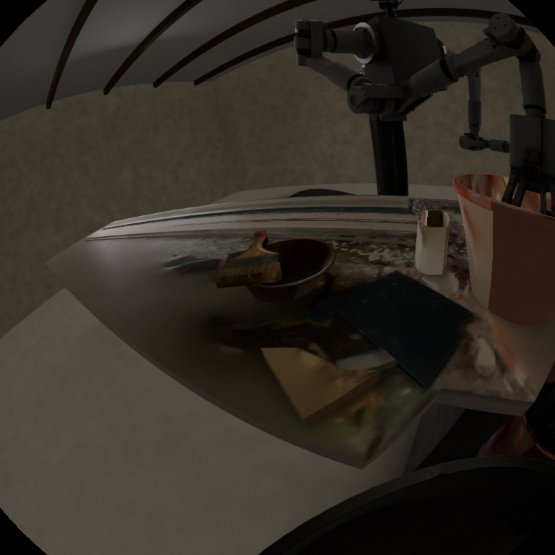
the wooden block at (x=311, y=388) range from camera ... 0.223 metres
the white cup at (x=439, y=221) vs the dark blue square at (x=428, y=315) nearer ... the dark blue square
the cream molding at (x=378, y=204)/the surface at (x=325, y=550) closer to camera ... the surface at (x=325, y=550)
